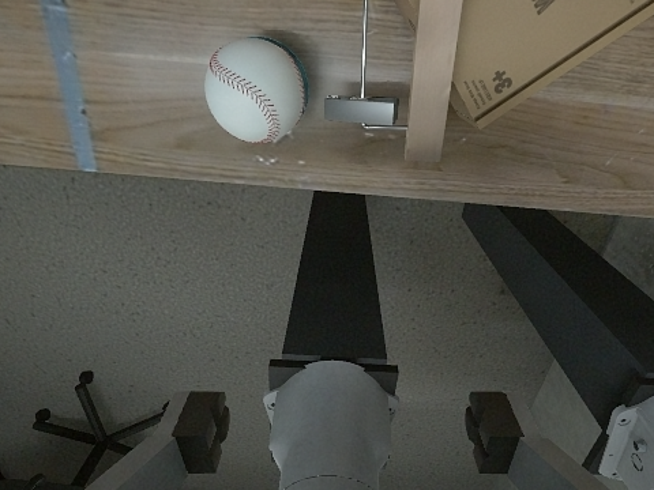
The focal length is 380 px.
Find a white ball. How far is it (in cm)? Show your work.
Location: (247, 106)
Edge pixels: (208, 105), (300, 74)
Size in pixels = sqrt((300 - 208)**2 + (105 - 74)**2) = 97 px
Real size ~ 6.9 cm
Depth = focal length * real size / size in pixels = 380 * 6.9 / 97 = 27.0 cm
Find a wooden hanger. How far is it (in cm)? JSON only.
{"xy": [427, 51], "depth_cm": 26.5}
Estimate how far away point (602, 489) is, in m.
0.09
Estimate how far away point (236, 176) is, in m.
0.39
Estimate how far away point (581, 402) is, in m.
1.47
